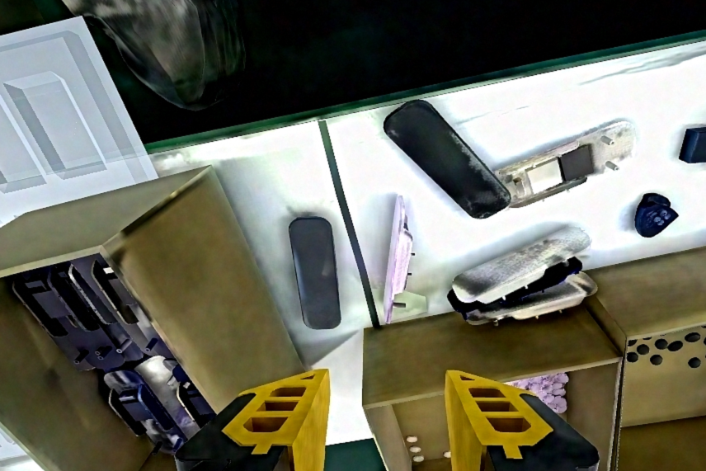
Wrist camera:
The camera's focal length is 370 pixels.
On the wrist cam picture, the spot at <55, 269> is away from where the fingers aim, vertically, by 18 millimetres up.
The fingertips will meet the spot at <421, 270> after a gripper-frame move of 27 millimetres to the right, 11 millimetres down and 147 millimetres forward.
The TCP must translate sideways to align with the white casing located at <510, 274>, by 89 millimetres to the right.
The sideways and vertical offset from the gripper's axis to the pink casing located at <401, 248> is 9 millimetres to the right and 20 millimetres up.
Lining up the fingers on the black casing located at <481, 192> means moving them 63 millimetres to the right and 56 millimetres up.
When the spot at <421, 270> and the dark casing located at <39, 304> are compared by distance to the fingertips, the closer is the spot at <421, 270>.
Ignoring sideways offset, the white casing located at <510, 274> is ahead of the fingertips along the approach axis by 121 millimetres.
